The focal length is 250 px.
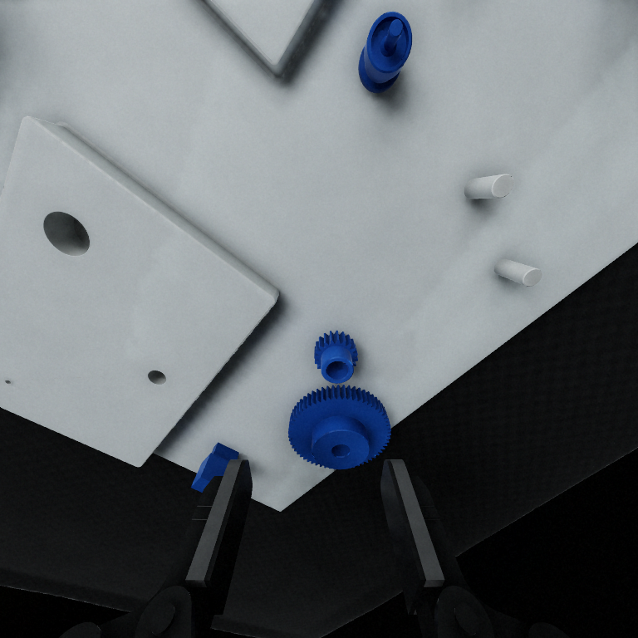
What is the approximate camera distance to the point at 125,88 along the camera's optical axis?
9.2 centimetres

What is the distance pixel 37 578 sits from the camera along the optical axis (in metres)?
0.264

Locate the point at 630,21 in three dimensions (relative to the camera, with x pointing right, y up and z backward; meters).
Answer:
(0.105, 0.100, -0.085)

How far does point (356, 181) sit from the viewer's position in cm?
10.5

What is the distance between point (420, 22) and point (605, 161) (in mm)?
91

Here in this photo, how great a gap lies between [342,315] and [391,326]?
2.7 cm

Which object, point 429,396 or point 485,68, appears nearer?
point 485,68

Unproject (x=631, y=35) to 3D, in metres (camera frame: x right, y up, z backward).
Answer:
(0.107, 0.097, -0.086)

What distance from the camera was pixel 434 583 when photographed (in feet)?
0.224

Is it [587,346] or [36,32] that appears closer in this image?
[36,32]

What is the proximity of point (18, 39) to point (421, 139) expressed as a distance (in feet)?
0.480

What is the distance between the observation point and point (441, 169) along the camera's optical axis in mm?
103

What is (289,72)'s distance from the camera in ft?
0.295

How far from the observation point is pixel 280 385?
0.149 meters

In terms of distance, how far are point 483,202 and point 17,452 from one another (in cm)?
33.4

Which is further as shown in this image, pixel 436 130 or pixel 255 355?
pixel 255 355

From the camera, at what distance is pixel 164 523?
22.1 centimetres
